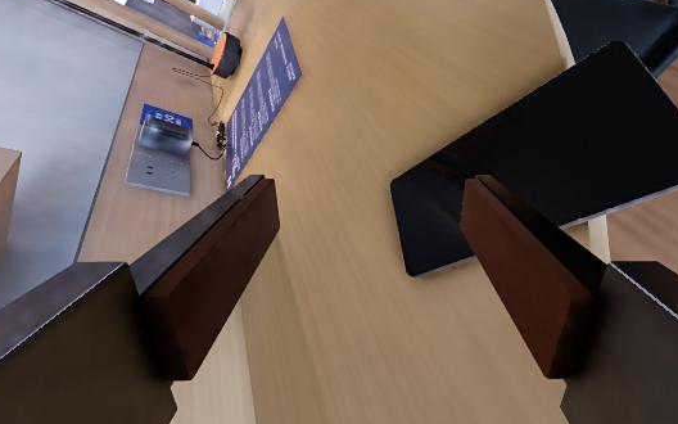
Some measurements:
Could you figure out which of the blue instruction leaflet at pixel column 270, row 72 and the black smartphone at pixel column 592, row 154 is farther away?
the blue instruction leaflet
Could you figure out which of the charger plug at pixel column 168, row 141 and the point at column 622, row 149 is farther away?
the charger plug at pixel column 168, row 141
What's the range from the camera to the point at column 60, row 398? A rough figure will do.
3 cm
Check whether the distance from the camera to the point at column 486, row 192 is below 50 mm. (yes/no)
no
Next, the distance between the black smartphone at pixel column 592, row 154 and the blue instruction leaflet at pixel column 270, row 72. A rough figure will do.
53 cm
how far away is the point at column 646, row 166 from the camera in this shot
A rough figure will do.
11 cm
